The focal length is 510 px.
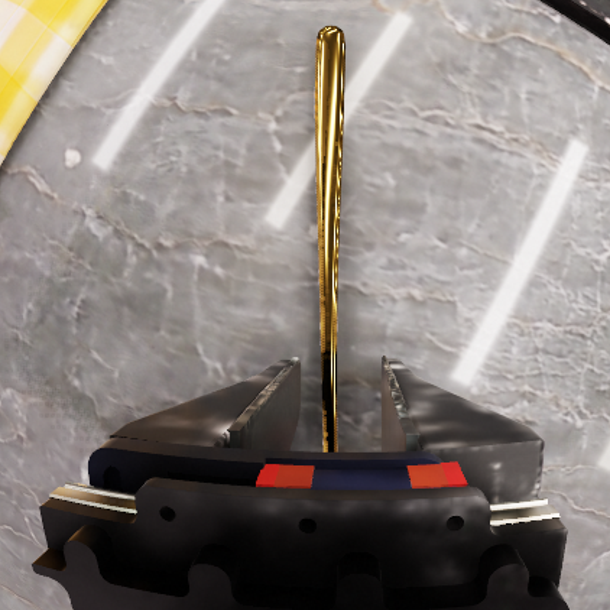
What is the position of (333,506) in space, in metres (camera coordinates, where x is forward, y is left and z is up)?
(0.066, -0.003, -0.027)

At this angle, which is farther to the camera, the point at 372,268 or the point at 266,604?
the point at 372,268

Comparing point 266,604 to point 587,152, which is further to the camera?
point 587,152

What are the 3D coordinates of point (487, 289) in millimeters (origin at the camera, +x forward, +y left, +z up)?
(162, -60, 4)

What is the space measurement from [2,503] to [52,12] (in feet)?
0.67

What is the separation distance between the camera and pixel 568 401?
0.16 m

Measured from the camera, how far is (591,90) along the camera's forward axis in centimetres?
15.7

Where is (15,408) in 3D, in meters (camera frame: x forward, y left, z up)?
(0.181, 0.115, -0.044)

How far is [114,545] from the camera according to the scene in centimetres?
7.0

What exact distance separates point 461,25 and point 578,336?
0.12 metres

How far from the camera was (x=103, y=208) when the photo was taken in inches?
6.91

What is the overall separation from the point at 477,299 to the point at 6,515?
0.682 feet

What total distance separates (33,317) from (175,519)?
142mm

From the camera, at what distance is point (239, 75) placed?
0.557 feet

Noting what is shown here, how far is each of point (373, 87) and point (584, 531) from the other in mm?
181

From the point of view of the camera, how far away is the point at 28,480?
181 millimetres

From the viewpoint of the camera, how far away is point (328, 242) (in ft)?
0.52

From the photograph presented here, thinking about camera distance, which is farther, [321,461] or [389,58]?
[389,58]

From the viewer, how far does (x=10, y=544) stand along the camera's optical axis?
183 millimetres

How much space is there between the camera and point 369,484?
72mm

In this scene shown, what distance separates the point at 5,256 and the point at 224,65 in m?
0.11
